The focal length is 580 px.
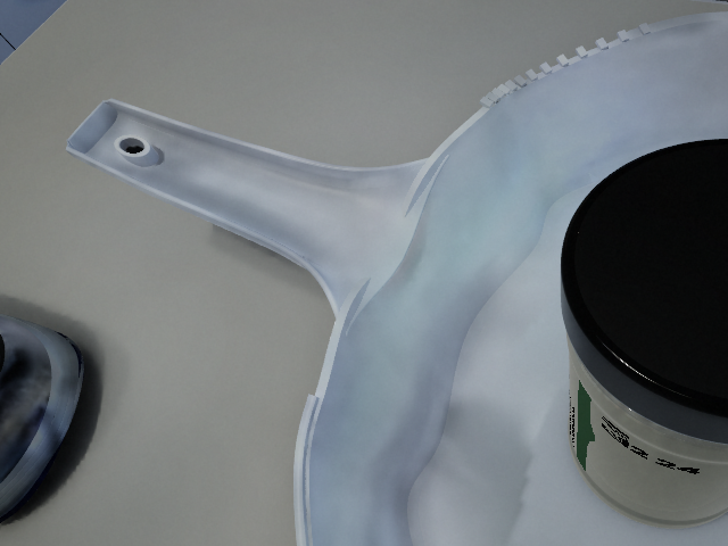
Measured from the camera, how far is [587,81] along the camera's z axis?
19.7 cm

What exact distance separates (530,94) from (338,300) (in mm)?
97

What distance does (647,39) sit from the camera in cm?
19.1

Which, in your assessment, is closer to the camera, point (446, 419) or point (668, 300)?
point (668, 300)

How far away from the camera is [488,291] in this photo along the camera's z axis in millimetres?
209

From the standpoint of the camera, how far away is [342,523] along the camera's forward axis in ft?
0.499

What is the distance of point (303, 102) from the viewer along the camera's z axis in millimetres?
303

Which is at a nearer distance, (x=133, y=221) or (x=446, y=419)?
(x=446, y=419)

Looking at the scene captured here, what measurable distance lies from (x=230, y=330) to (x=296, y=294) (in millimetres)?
32

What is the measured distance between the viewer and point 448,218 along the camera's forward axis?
0.627 feet

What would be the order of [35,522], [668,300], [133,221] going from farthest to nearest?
[133,221], [35,522], [668,300]

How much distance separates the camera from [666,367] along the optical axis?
0.083 meters

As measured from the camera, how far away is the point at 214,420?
0.735ft

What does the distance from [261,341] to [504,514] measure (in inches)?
4.47

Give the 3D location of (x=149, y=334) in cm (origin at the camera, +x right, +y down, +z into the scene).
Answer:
(-9.4, 2.7, 25.5)

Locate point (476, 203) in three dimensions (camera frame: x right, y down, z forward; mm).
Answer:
(38, -24, 195)

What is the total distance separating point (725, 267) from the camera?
87 millimetres

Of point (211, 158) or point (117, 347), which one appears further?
point (117, 347)

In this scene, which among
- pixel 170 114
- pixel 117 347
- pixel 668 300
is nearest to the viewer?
pixel 668 300

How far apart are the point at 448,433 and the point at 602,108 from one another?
4.93 inches

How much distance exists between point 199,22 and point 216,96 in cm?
7.9

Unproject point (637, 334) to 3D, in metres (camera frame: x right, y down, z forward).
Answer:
(0.041, 0.009, 0.086)

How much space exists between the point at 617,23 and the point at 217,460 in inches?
10.09
